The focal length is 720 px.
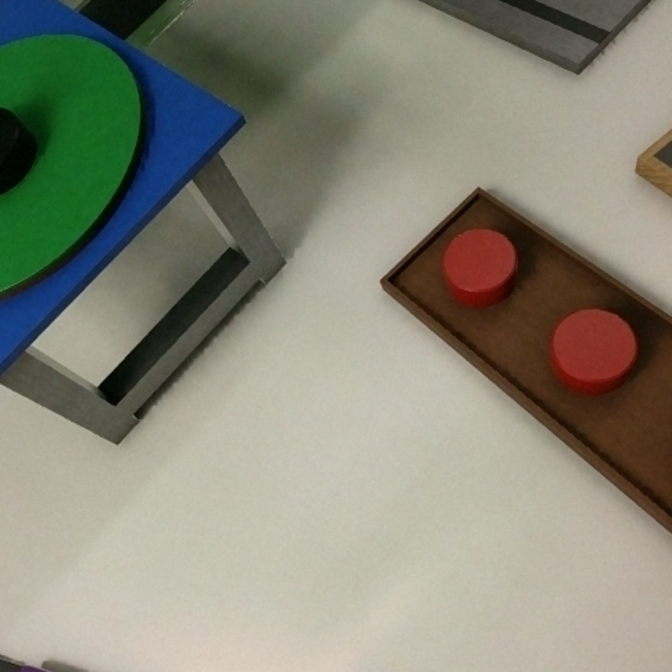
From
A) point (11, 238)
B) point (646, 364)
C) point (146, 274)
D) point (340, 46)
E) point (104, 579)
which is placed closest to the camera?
point (11, 238)

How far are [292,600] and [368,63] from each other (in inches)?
12.95

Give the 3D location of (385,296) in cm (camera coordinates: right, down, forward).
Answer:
(2.7, -2.2, 39.9)

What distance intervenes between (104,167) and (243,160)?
0.159 metres

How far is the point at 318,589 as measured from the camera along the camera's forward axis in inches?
13.66

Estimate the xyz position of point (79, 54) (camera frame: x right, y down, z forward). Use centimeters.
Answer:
(-12.8, -14.1, 34.8)

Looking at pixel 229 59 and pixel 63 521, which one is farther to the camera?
pixel 229 59

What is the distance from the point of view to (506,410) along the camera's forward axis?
35.9 centimetres

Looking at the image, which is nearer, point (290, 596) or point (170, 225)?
point (290, 596)

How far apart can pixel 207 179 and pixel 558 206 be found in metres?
0.190

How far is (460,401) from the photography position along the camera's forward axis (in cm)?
36.6

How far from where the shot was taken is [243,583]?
1.168 feet

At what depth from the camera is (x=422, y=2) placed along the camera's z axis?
1.561 ft

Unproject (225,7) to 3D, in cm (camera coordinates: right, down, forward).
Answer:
(-8.2, -24.5, 52.4)

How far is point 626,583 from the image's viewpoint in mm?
319

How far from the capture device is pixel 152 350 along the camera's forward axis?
0.387 metres

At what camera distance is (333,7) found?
0.496 metres

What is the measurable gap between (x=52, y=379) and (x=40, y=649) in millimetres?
145

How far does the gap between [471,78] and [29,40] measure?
25.6cm

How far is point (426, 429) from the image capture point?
0.365m

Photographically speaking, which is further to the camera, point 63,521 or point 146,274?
point 146,274

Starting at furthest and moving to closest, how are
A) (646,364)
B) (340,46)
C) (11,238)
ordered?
(340,46) → (646,364) → (11,238)

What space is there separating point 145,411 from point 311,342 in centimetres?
10.3
